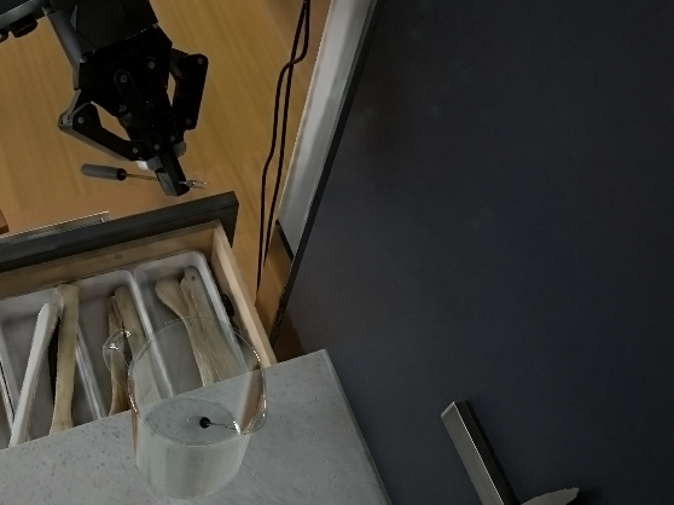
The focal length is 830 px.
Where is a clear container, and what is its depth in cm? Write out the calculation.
Position in the image: (176, 453)
Edges: (131, 422), (266, 379)
Size in the image = sqrt((266 - 131)^2 + (422 - 379)^2) = 142 px
True size ≈ 12.4 cm
Depth = focal length * true size / size in the image = 830 * 12.4 / 142 = 72.5 cm
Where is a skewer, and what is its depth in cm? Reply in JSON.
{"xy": [94, 170], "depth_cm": 76.5}
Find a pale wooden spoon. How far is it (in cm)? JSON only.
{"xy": [65, 321], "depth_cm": 104.8}
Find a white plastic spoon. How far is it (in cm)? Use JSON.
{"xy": [45, 321], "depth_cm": 103.6}
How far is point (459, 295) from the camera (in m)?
0.624
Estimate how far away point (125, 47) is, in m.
0.610
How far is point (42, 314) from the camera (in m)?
1.040
